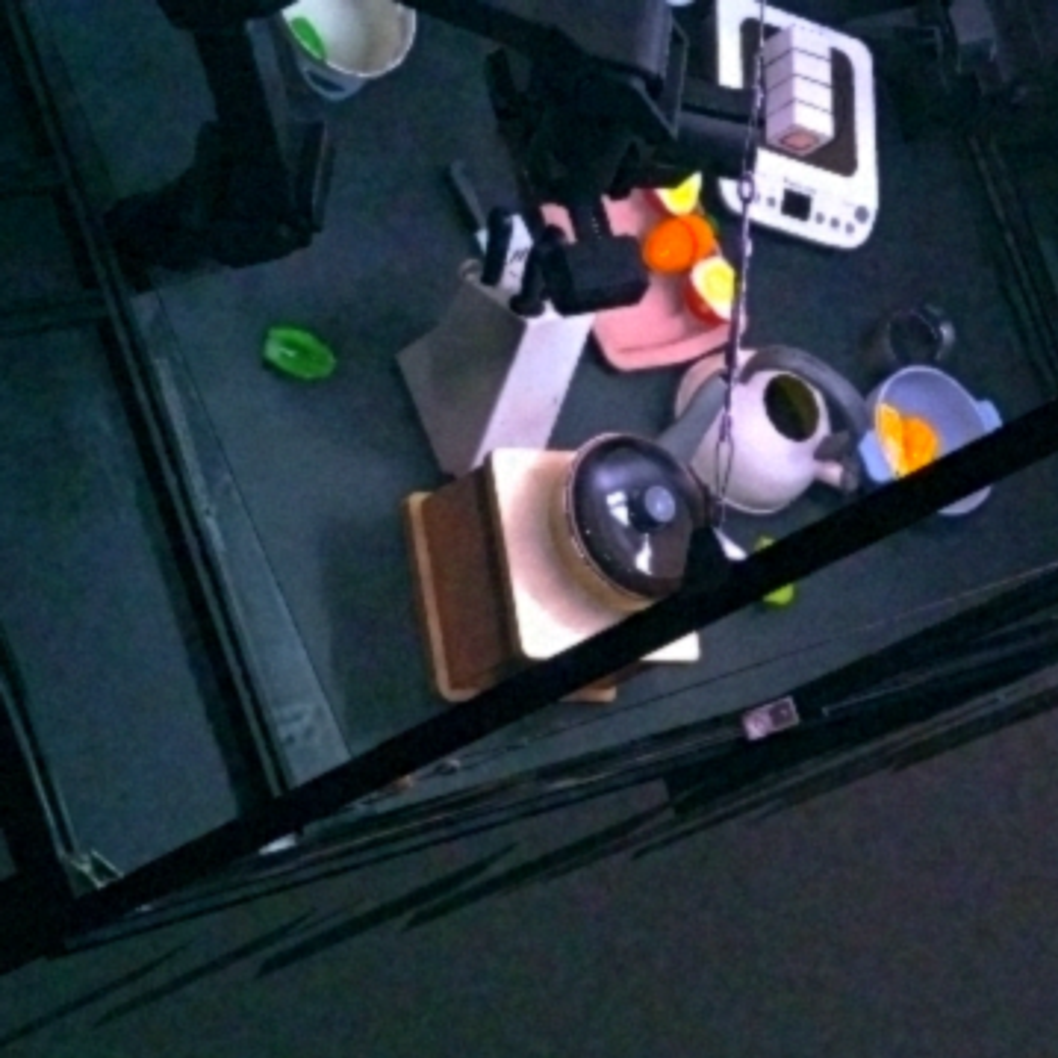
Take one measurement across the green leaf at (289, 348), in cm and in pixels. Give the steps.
Actual size ≈ 5.2 cm
Endpoints: (265, 336), (332, 370)
Size in pixels = √((332 − 265)² + (370 − 336)²) = 75 px
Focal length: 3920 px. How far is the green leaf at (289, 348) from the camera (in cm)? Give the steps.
Depth = focal length × actual size / size in pixels = 3920 × 5.2 / 75 = 271.8 cm
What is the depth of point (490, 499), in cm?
263.0
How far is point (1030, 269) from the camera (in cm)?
317.7
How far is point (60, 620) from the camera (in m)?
2.502
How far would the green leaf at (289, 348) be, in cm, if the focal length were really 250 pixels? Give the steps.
Depth = focal length × actual size / size in pixels = 250 × 5.2 / 75 = 17.3 cm
